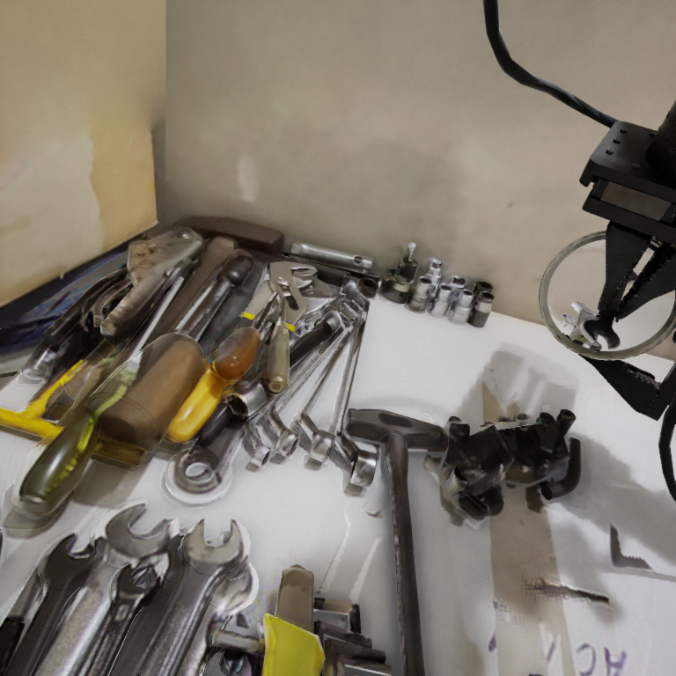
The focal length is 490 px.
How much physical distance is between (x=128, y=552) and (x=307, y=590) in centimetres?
10.3

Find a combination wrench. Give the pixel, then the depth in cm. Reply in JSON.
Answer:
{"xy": [175, 619], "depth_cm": 25.0}

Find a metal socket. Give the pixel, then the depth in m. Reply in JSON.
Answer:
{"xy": [483, 306], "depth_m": 0.555}

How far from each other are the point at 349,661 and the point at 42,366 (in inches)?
11.50

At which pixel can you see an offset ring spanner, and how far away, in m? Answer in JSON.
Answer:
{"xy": [262, 451], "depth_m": 0.342}

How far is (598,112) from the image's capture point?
1.041 ft

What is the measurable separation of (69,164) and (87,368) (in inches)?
6.31

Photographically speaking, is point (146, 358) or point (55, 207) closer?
point (146, 358)

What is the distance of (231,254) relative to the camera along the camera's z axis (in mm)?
520

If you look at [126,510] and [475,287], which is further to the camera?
[475,287]

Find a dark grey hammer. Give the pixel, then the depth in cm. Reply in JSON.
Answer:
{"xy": [398, 435], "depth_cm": 38.0}

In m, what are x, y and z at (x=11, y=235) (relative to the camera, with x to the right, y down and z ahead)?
(-0.232, -0.073, 0.346)

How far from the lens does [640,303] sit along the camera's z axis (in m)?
0.288

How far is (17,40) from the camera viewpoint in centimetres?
30.2

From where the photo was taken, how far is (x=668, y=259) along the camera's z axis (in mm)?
250

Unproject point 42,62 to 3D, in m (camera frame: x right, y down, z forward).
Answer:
(-0.197, -0.184, 0.324)

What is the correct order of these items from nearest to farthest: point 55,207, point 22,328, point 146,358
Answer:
point 146,358
point 55,207
point 22,328

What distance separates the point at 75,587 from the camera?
25.6cm

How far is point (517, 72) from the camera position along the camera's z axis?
0.258 metres

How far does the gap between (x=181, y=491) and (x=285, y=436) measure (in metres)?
0.079

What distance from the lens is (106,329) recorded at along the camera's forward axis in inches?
14.28
